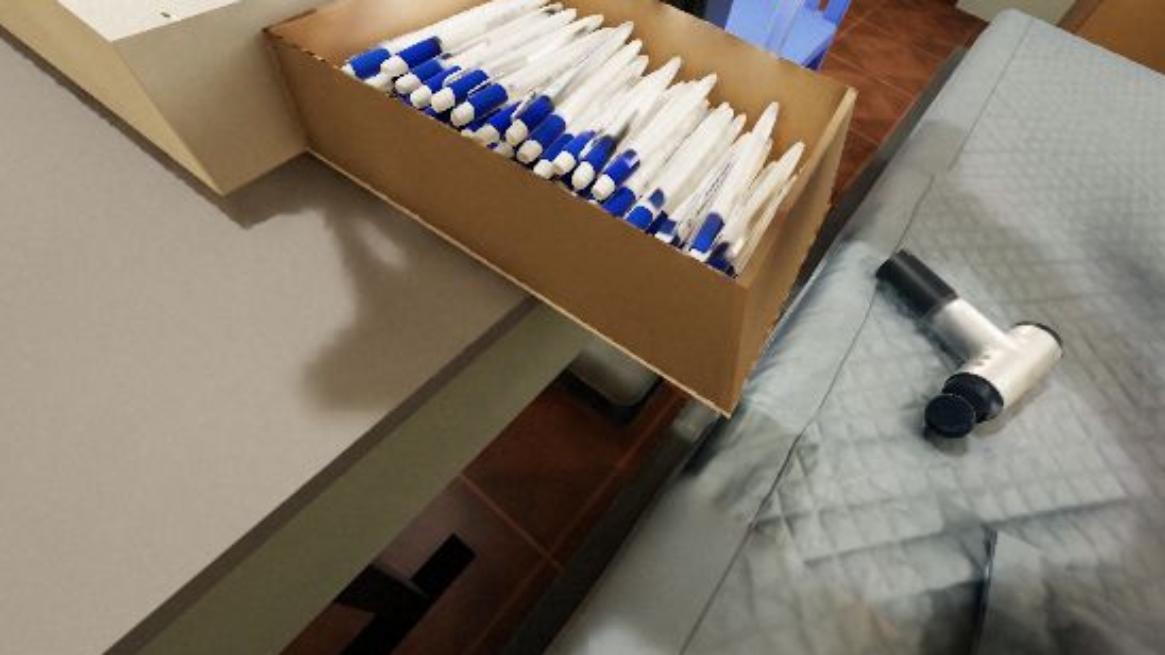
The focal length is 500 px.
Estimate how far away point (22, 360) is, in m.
0.190
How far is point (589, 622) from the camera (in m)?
0.406
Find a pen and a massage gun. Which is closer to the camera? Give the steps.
Pen: at (632, 115), depth ≈ 25.3 cm
Massage gun: at (985, 368), depth ≈ 53.1 cm
Comparison: 25.3 < 53.1
Answer: pen
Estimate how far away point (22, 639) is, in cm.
14.8
